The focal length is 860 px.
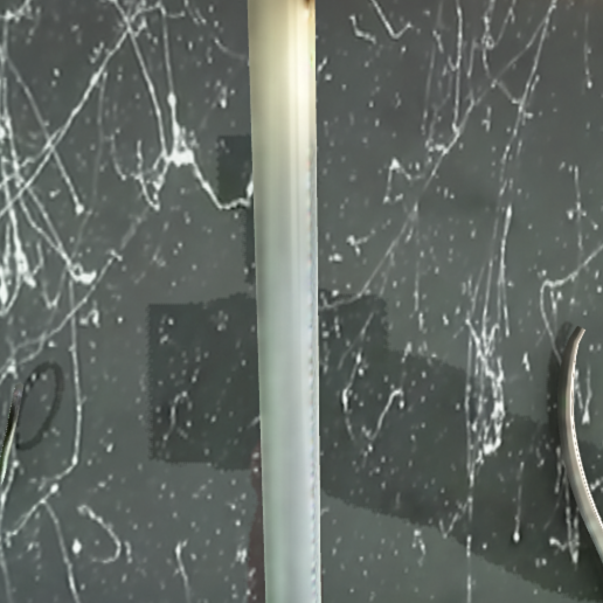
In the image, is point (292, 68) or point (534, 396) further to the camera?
point (534, 396)

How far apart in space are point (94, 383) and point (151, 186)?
0.145ft

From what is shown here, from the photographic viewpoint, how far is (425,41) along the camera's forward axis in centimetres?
17.9

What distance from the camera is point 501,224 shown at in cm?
18.4

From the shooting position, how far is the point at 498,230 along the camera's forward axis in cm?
18.5

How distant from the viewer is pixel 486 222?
0.605 ft

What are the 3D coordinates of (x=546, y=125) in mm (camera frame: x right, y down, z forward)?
(52, -37, 182)

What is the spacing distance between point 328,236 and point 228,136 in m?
0.030

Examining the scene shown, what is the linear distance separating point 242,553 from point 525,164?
10.5 centimetres

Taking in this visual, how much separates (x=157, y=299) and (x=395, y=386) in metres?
0.055

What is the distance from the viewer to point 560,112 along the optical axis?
182 mm

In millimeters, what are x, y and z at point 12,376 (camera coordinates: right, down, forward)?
(-62, 16, 185)

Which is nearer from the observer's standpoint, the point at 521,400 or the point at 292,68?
the point at 292,68

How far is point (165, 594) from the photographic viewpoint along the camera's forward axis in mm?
193

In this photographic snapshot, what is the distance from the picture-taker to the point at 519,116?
0.595 ft

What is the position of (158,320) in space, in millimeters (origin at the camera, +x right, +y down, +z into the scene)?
(-31, 4, 185)

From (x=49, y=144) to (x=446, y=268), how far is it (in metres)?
0.087

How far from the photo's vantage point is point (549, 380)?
0.622 ft

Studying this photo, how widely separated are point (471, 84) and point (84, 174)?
8.3 centimetres

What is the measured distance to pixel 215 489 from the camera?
190 mm

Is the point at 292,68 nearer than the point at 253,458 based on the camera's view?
Yes
